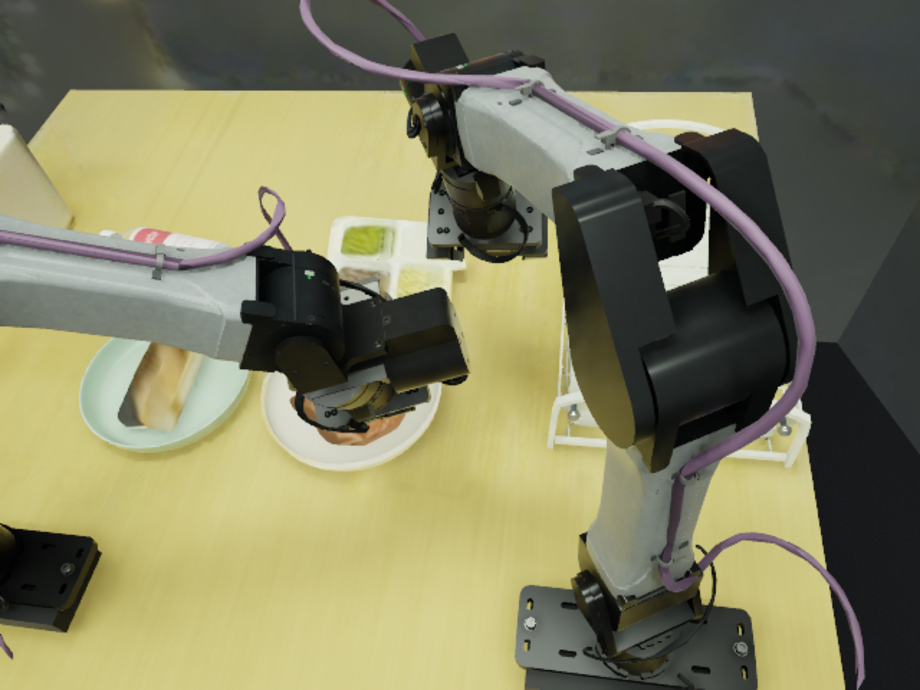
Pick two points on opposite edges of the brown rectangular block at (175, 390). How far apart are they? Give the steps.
True size ≈ 4.2 cm
Edge pixels: (154, 381), (187, 396)
Size in pixels = sqrt((187 - 154)^2 + (396 - 381)^2) = 36 px
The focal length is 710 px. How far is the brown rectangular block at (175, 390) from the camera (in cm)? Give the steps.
Distance from the camera = focal length * true size / size in pixels = 710 * 4.2 / 36 = 82.8 cm
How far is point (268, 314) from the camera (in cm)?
44.3
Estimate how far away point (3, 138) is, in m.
0.93
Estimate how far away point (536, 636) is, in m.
0.62
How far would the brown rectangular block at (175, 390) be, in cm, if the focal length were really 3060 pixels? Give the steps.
Distance from the camera = focal length * true size / size in pixels = 3060 * 4.2 / 36 = 357.0 cm
